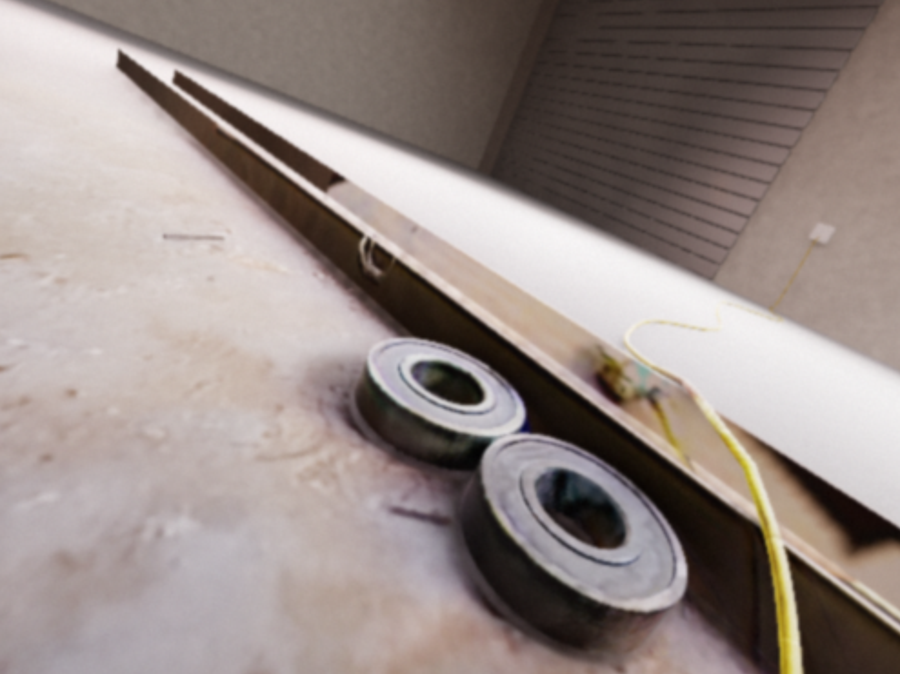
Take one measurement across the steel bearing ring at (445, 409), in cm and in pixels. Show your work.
Actual size ≈ 8.3 cm
Edges: (361, 367), (501, 437)
Apparent size = sqrt((501 - 361)^2 + (437 - 367)^2) = 157 px
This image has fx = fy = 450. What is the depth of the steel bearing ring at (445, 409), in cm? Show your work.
Distance from the camera = focal length * actual size / apparent size = 450 * 8.3 / 157 = 23.8 cm
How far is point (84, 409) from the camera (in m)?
0.183
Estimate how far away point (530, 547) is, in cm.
16.9
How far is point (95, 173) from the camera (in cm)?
42.4
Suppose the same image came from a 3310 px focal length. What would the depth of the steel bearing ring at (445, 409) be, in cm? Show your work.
Distance from the camera = focal length * actual size / apparent size = 3310 * 8.3 / 157 = 175.0 cm
